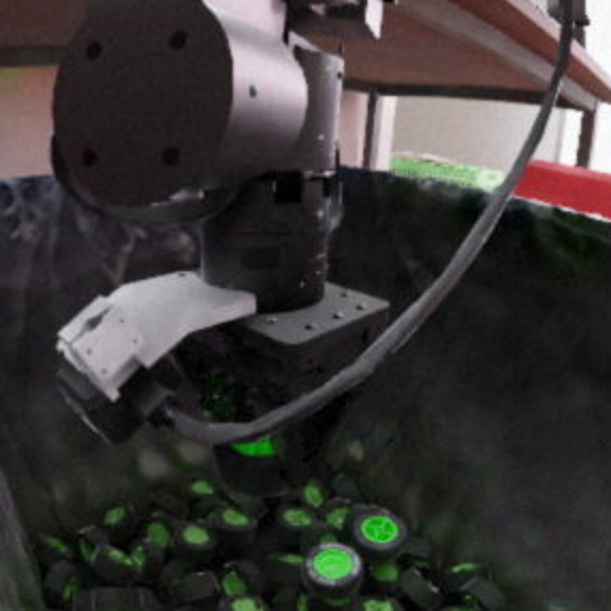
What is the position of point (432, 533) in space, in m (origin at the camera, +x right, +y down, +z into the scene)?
(0.137, 0.255, 0.487)

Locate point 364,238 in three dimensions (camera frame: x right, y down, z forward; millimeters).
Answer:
(64, -74, 527)

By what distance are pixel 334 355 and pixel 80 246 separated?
33.6 centimetres

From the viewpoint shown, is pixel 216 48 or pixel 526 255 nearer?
pixel 216 48

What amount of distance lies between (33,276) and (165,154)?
371 mm

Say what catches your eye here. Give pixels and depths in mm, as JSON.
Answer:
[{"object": "black tire", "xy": [325, 584], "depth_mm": 335}, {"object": "plain dark tire", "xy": [236, 473], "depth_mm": 230}]

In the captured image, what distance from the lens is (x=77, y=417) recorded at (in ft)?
1.560

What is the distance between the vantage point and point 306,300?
20.5 centimetres

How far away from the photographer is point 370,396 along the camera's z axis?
0.563 m

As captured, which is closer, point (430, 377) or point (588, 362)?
point (588, 362)

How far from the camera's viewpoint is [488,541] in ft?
1.343

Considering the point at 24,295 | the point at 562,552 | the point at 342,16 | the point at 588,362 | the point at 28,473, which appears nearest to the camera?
the point at 342,16

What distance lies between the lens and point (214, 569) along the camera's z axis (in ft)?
1.558

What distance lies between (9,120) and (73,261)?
787 millimetres

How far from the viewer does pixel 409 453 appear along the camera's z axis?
1.696ft

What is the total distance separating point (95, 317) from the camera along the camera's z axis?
0.144m

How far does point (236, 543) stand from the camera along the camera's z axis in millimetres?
454

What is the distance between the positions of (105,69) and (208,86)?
0.031 meters
